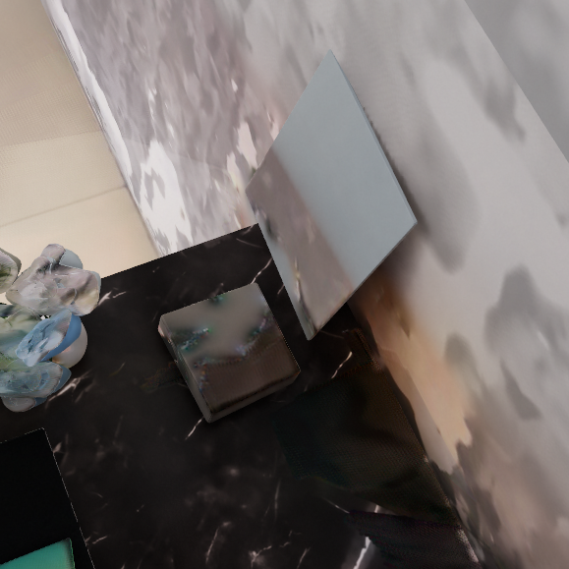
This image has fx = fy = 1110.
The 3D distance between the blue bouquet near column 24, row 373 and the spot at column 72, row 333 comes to 0.2 ft.
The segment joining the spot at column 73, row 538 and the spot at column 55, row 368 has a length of 0.6 ft.
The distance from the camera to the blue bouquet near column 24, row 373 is 3.9 ft.
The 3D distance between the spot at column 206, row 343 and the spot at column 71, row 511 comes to 0.9 ft.
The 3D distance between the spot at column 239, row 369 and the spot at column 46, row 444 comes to 0.9 ft.
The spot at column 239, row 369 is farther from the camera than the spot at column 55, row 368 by 0.6 ft.
